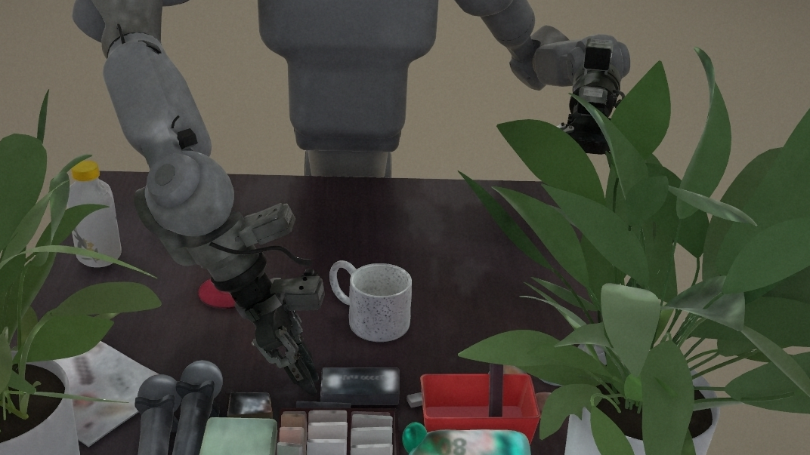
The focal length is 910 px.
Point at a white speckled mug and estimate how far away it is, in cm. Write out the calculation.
Pixel: (372, 312)
Edge pixels: (367, 340), (371, 264)
Span in pixels = √((371 − 367)² + (340 − 264)²) = 76 px
True span ≈ 11.5 cm
Distance = focal length × true span ÷ span in pixels = 910 × 11.5 ÷ 76 = 137.7 cm
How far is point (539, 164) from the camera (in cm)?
100.5
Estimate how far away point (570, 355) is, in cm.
96.9
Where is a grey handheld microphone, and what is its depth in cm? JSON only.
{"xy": [159, 397], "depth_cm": 113.8}
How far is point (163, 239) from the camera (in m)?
1.062
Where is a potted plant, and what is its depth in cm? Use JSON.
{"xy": [30, 417], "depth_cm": 95.7}
